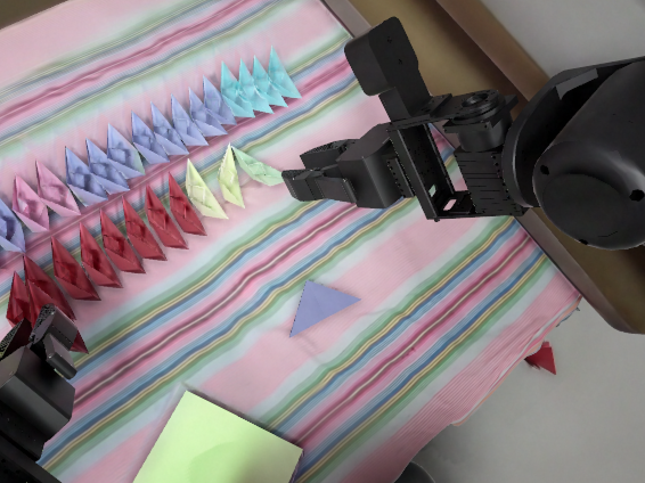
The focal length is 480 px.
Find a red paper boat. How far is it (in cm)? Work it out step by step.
Location: (76, 286)
Edges: (51, 246), (87, 300)
Apparent size = sqrt((87 - 51)**2 + (300 - 246)**2) = 65 px
Actual size ~ 7.2 cm
Distance from the camera = focal length * actual size / apparent size = 480 * 7.2 / 65 = 53.2 cm
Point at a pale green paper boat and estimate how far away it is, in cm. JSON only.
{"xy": [230, 175], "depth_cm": 58.6}
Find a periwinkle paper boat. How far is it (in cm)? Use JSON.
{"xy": [170, 147], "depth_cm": 58.7}
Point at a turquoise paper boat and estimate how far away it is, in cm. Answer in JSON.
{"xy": [285, 83], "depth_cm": 65.2}
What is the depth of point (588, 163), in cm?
27.0
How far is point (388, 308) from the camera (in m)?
0.573
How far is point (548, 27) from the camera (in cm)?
41.0
